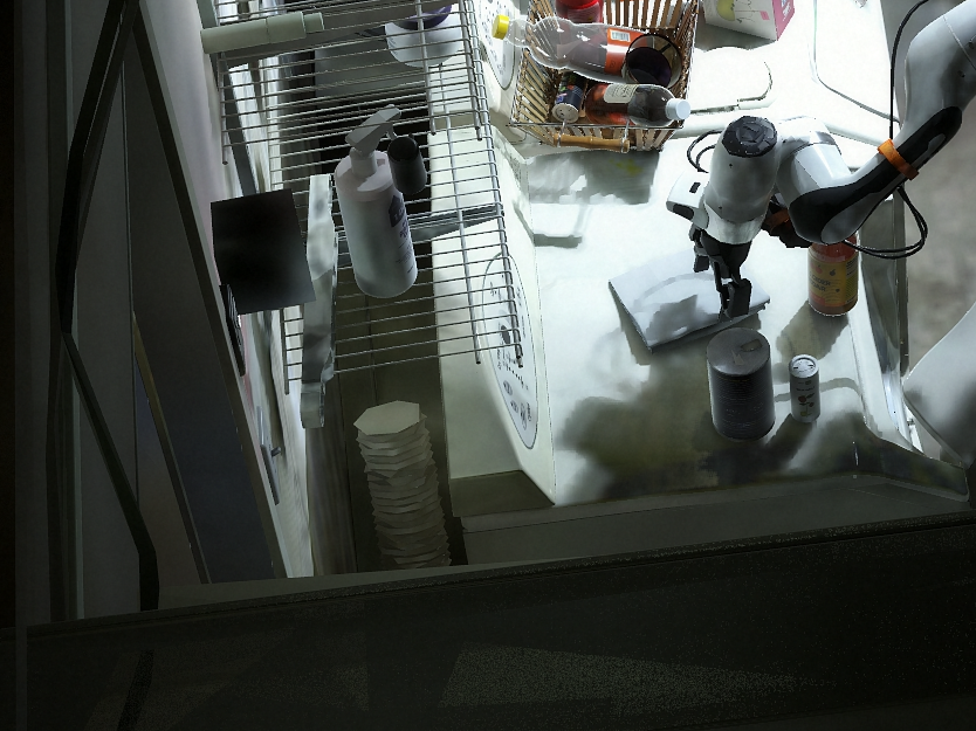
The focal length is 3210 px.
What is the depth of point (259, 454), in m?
3.672
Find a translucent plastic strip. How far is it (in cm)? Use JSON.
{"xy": [327, 260], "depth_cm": 412.4}
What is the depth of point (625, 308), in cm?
447.9
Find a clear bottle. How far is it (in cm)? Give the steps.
Position in the image: (582, 57)
Opposite edges: (560, 72), (570, 21)
Size in pixels = sqrt((570 - 560)^2 + (72 - 21)^2) = 52 px
Physical size ≈ 7.6 cm
Distance from the camera = focal length * physical size / size in pixels = 3210 * 7.6 / 52 = 469.2 cm
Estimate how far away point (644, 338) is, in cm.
442.7
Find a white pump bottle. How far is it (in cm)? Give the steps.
Position in the image: (368, 205)
Opposite edges: (344, 228), (406, 215)
Size in pixels = sqrt((406 - 344)^2 + (228 - 215)^2) = 63 px
Physical size ≈ 8.0 cm
Distance from the camera = focal length * physical size / size in pixels = 3210 * 8.0 / 63 = 407.6 cm
